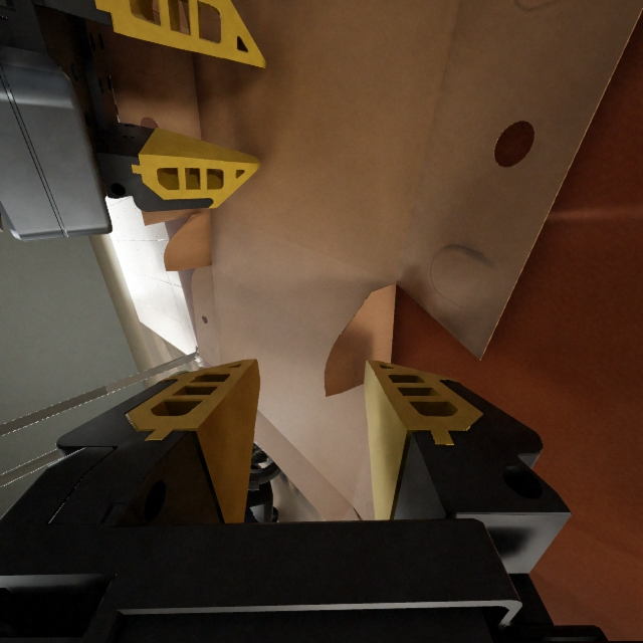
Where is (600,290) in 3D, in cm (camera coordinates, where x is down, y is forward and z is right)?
(-0.9, 8.4, 8.2)

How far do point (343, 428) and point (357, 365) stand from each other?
3.11 inches

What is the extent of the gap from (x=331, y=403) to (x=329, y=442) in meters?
0.037

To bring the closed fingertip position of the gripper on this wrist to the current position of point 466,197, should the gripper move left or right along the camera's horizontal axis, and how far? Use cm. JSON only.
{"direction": "right", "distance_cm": 5.1}

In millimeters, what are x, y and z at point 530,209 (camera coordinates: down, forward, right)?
(-30, 75, 56)

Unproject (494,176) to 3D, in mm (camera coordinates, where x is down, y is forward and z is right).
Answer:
(-42, 82, 50)

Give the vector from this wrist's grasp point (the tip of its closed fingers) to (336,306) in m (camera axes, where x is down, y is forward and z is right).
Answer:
(-0.031, 0.038, 0.012)

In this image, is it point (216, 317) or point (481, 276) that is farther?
point (216, 317)

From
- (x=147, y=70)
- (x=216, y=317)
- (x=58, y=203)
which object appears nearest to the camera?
(x=58, y=203)

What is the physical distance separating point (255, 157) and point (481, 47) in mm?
126

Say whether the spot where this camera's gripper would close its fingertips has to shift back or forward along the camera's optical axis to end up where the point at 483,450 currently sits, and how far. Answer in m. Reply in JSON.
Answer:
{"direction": "back", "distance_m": 0.069}

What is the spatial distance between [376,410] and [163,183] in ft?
0.488

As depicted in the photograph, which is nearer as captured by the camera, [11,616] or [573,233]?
[11,616]

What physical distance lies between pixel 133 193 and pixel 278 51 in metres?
0.097

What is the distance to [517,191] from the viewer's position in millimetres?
77

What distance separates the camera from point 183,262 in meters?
0.237

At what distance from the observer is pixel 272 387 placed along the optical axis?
24.5 centimetres

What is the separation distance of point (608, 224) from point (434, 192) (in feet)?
0.162

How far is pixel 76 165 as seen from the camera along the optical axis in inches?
2.99

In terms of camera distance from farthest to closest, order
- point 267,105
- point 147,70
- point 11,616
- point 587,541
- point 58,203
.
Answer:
point 147,70, point 267,105, point 587,541, point 58,203, point 11,616

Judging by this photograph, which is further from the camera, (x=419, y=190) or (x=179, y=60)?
(x=179, y=60)

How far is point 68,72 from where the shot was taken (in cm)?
11.1

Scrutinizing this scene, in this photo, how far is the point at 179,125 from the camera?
195 millimetres

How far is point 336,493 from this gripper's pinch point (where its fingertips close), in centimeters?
14.7

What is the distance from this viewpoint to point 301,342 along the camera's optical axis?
19.6 cm

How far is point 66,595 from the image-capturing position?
4.2 centimetres

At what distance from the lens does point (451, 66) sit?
0.089 meters
